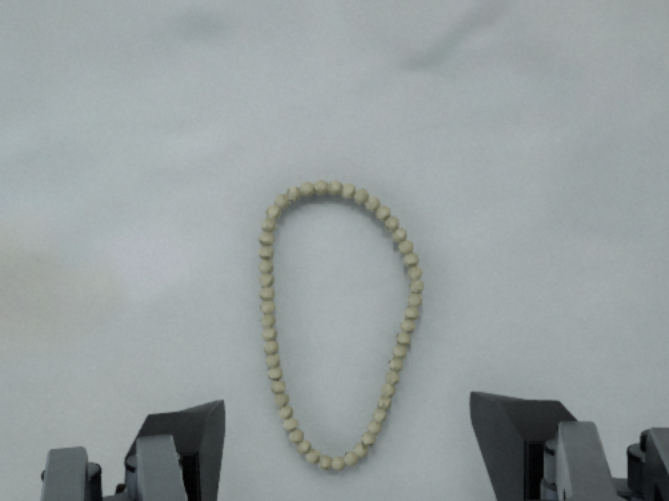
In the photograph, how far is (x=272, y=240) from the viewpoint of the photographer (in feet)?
0.815

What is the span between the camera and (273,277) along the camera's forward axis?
251 mm

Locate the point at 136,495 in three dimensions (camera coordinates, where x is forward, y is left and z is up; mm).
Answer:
(162, 32, -39)

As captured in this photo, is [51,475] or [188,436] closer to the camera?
[51,475]

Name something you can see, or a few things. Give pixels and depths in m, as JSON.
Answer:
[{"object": "beige bead necklace", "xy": [304, 448], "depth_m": 0.255}]

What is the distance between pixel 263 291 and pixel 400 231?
0.037 metres

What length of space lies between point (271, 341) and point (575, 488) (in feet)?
0.431

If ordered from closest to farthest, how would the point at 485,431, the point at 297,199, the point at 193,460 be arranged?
the point at 193,460 < the point at 485,431 < the point at 297,199

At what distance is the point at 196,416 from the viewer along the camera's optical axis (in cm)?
19.4

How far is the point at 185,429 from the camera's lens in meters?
0.185

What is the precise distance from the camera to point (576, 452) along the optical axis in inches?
5.64

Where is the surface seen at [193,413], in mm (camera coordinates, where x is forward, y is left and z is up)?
(196, 27, -32)

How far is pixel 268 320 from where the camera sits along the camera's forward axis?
0.251m

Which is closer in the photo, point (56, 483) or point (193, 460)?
point (56, 483)

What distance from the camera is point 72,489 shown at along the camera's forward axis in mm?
133

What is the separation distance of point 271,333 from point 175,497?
0.122 meters

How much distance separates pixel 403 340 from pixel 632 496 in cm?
9.7

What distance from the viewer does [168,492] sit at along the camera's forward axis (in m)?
0.132
